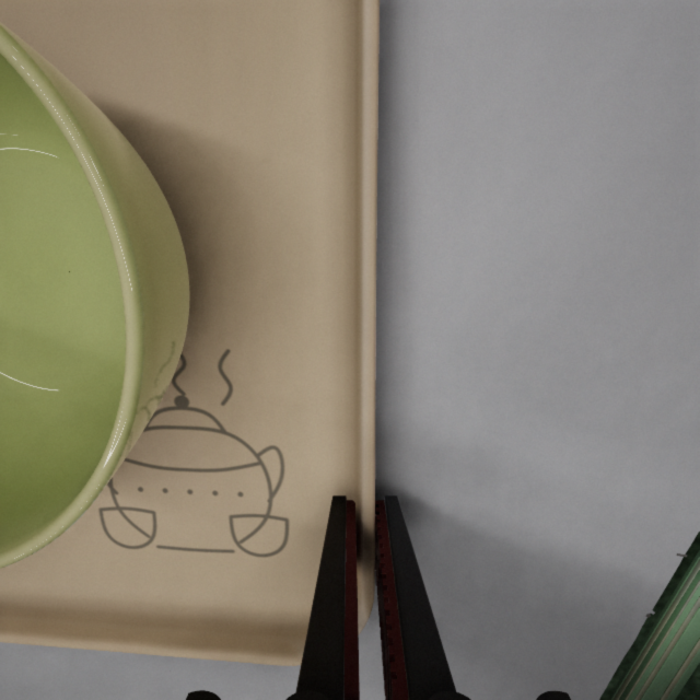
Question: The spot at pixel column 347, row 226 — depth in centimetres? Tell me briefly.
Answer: That's 14.0 cm.

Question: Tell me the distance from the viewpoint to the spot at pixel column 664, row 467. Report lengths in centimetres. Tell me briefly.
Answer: The spot at pixel column 664, row 467 sits about 15.8 cm away.

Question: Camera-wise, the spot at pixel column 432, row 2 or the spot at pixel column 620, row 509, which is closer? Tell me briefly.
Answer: That would be the spot at pixel column 432, row 2.

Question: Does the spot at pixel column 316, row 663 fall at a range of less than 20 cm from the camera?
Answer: Yes.

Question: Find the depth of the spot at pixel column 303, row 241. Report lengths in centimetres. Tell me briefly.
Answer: 14.3 cm, roughly.

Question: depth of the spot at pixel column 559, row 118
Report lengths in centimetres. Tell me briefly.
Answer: About 13.6 cm.

